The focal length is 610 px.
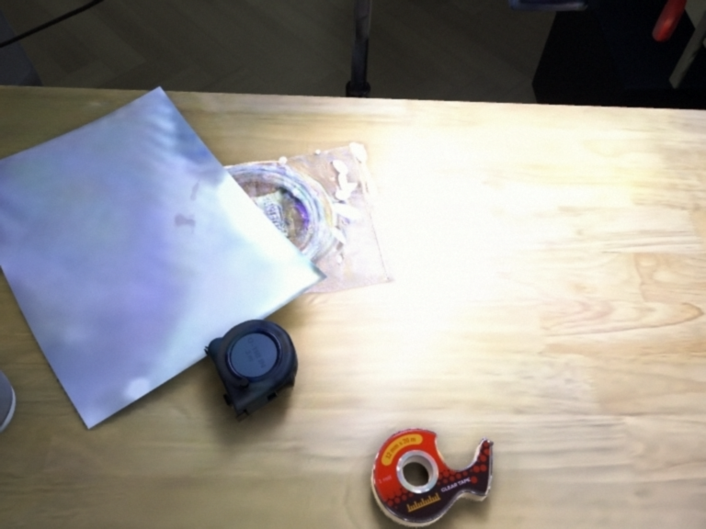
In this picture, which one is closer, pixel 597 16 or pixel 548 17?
pixel 597 16

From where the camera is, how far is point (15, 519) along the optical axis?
0.417 m

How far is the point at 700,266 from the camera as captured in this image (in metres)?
0.550

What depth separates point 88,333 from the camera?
0.484 m

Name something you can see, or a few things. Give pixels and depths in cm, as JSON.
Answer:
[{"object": "tape dispenser", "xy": [404, 451], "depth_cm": 43.7}, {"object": "tape measure", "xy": [245, 351], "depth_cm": 45.3}]

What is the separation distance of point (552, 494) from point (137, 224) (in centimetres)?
39.7

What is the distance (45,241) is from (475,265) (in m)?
0.376

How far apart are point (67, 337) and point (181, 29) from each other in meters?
1.469

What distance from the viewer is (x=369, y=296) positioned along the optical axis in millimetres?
521

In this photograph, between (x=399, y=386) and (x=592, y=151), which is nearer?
(x=399, y=386)

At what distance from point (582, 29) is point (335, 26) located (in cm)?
76.5

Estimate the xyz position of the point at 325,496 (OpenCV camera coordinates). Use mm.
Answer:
(-19, 164, 433)

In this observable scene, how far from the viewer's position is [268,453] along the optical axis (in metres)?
0.447

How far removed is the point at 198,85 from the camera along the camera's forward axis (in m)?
1.617

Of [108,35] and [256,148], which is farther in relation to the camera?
[108,35]

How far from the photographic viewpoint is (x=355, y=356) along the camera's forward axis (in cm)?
49.1

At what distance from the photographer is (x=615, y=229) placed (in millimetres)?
569

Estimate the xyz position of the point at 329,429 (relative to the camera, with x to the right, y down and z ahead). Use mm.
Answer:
(-18, 124, 458)
